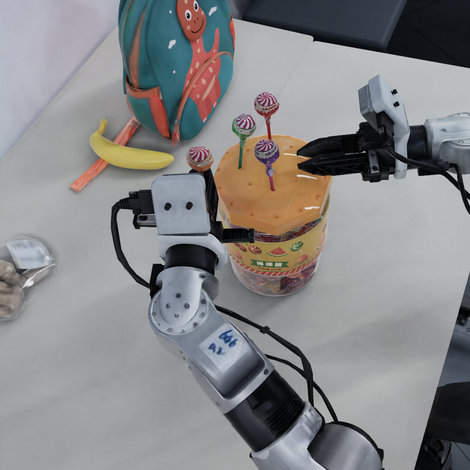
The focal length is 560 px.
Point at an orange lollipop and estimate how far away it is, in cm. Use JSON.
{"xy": [203, 159], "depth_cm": 57.5}
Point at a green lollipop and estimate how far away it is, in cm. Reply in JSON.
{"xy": [247, 125], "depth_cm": 62.6}
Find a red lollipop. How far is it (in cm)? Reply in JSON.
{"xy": [267, 106], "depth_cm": 64.4}
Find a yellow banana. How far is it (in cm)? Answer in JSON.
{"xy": [117, 155], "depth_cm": 97.2}
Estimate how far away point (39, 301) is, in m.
0.862
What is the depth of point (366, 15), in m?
1.658
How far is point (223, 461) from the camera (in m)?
0.713
